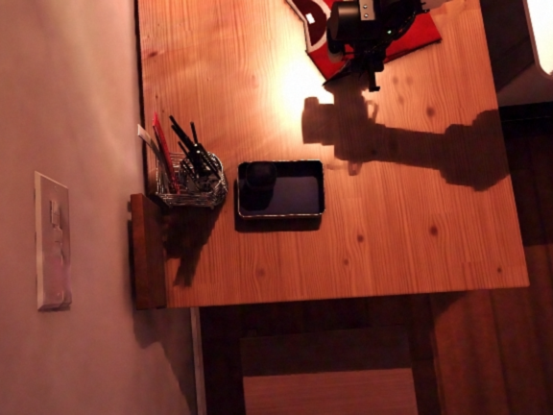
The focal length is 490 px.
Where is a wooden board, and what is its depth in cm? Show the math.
Pixel: (153, 280)
Edge pixels: (144, 196), (151, 308)
Apparent size = √((151 - 144)² + (308 - 196)²) = 112 px
True size ≈ 19.6 cm
Depth = focal length × true size / apparent size = 490 × 19.6 / 112 = 85.8 cm
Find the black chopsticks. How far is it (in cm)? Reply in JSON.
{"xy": [196, 152], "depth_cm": 78.9}
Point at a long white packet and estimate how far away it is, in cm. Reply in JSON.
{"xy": [148, 141], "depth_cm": 82.1}
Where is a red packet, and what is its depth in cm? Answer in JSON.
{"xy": [167, 158], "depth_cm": 88.3}
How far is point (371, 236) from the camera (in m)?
0.98
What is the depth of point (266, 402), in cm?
123.1
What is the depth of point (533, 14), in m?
1.02
